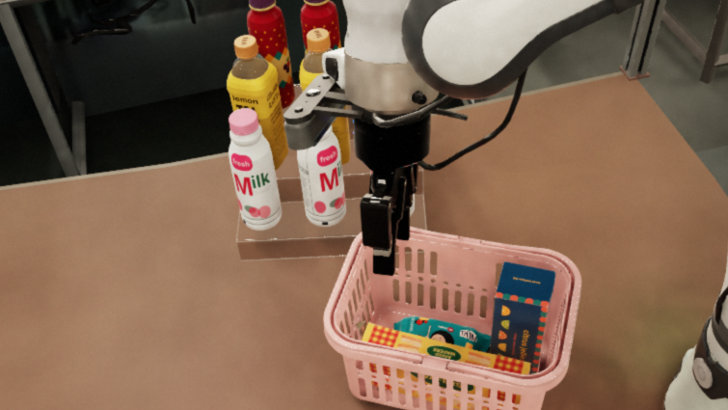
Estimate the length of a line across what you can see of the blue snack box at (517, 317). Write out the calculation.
True size ≈ 6.0 cm
Opposite edges: (493, 313), (546, 323)
Apparent size = sqrt((546 - 493)^2 + (323 - 313)^2) = 54 px
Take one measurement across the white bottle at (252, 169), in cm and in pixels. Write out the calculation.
True size ≈ 6.0 cm
Opposite edges: (232, 173), (273, 165)
Apparent size = sqrt((273 - 232)^2 + (173 - 165)^2) = 42 px
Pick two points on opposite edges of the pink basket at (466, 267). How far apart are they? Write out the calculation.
True size ≈ 28.2 cm
Opposite edges: (330, 295), (570, 351)
Apparent size = sqrt((570 - 330)^2 + (351 - 295)^2) = 246 px
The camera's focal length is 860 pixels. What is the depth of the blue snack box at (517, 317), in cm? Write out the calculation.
Depth = focal length * true size / apparent size = 860 * 6.0 / 54 = 95.6 cm
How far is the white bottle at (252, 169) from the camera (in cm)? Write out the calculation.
Depth = focal length * true size / apparent size = 860 * 6.0 / 42 = 122.9 cm
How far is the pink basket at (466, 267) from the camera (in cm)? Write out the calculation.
Depth = focal length * true size / apparent size = 860 * 28.2 / 246 = 98.6 cm
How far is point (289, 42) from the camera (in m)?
2.752
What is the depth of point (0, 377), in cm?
120.3
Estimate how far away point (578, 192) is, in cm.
131.8
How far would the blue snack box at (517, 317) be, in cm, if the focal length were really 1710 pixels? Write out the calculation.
Depth = focal length * true size / apparent size = 1710 * 6.0 / 54 = 190.0 cm
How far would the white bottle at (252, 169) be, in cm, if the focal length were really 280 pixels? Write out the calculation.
Depth = focal length * true size / apparent size = 280 * 6.0 / 42 = 40.0 cm
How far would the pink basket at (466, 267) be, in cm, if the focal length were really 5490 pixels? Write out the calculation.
Depth = focal length * true size / apparent size = 5490 * 28.2 / 246 = 629.3 cm
